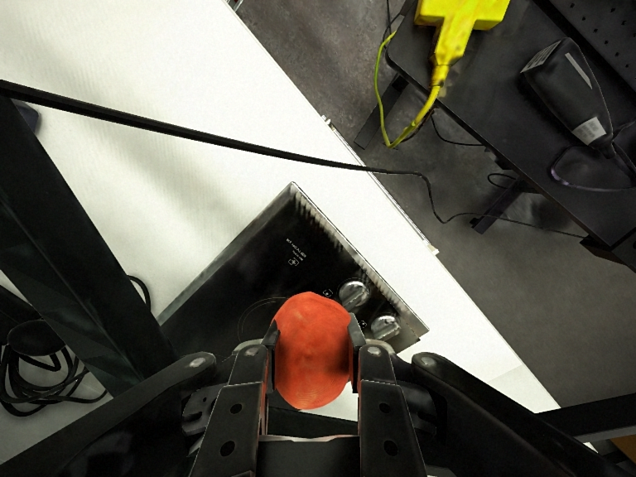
Relative to the camera, is the red-orange lumpy ball located at (308,363) nearer than the hob knob located at (349,291)? Reply YES or NO.
YES
Which sits further from the lens, pixel (8,76) or pixel (599,13)? Tell me briefly.
Of pixel (599,13) and pixel (8,76), the more remote from the camera is pixel (599,13).
I want to know how far pixel (310,171) is from the camera. In cm, please. Tell me briefly.
Pixel (310,171) lies at roughly 22.9 cm from the camera.
